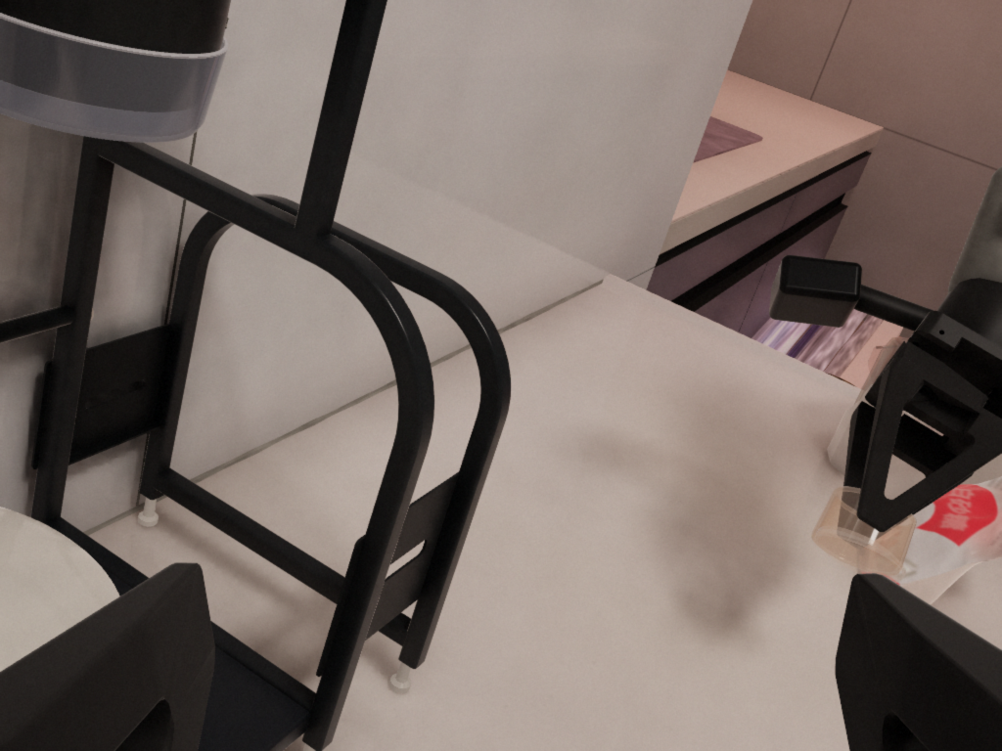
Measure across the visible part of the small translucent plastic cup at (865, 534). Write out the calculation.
Physical span ≈ 4.4 cm
Endpoints: (822, 513), (906, 554)
Span in pixels = sqrt((906 - 822)^2 + (554 - 513)^2) = 93 px
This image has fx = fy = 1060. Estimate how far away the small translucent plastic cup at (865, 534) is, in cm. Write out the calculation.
Distance = focal length * physical span / span in pixels = 1060 * 4.4 / 93 = 50.2 cm
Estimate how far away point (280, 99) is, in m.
0.53
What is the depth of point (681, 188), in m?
1.20
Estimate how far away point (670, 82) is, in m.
1.01
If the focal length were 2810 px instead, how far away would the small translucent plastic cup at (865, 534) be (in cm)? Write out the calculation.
Distance = focal length * physical span / span in pixels = 2810 * 4.4 / 93 = 132.9 cm
